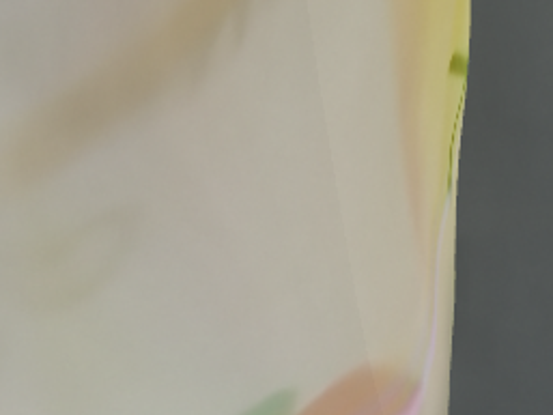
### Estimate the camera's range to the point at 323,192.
856 mm.

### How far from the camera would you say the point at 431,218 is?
About 981 mm from the camera.

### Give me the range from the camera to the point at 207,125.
It's 772 mm away.

